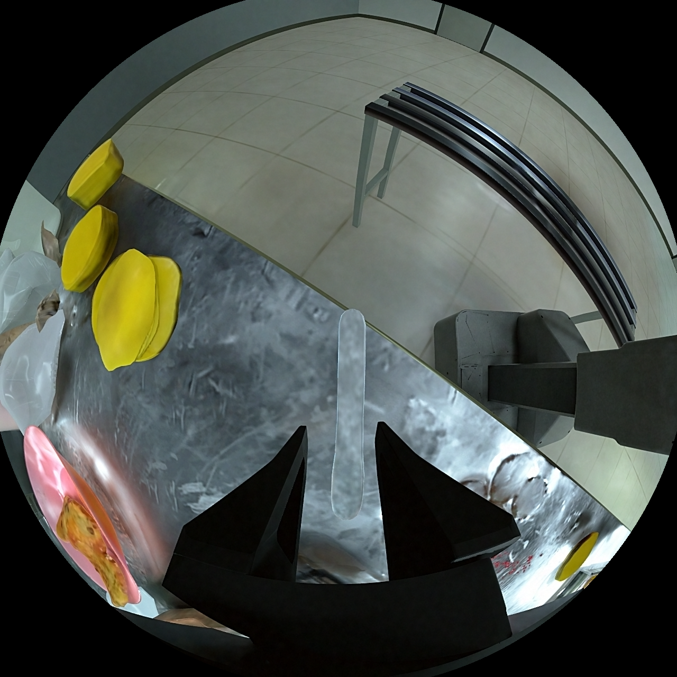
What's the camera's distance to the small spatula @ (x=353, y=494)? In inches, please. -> 5.0 inches
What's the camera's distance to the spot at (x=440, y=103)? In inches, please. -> 16.5 inches
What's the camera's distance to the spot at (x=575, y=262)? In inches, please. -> 15.4 inches
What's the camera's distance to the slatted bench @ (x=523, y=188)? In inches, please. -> 15.8 inches
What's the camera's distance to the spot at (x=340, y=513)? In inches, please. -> 5.0 inches
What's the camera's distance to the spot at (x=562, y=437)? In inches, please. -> 22.4 inches
